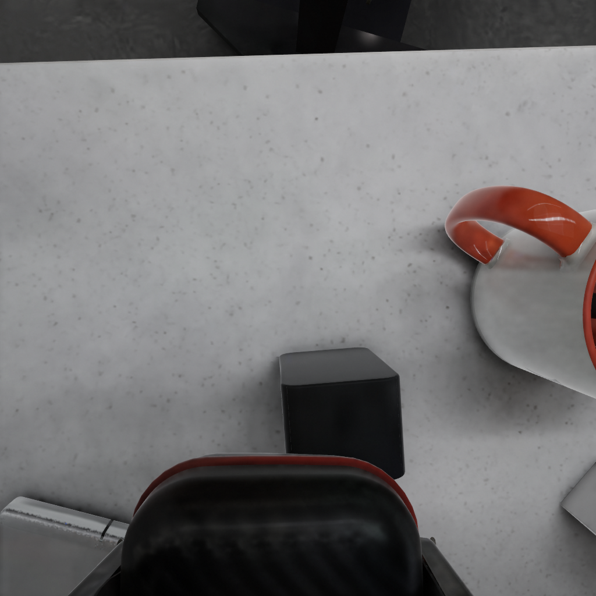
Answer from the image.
how about the surface at (261, 54), is it farther than 76 cm from the camera
True or false?
True.
I'd like the distance from the camera to the surface at (154, 167). Answer in cm. Roughly is fine.
The camera is 25 cm from the surface at (154, 167).
distance camera the surface at (216, 323)
Answer in cm. Roughly is fine.
Roughly 25 cm from the viewpoint.
How far back from the lens is the surface at (4, 288)? Answer in cm. Roughly is fine.
Roughly 25 cm from the viewpoint.
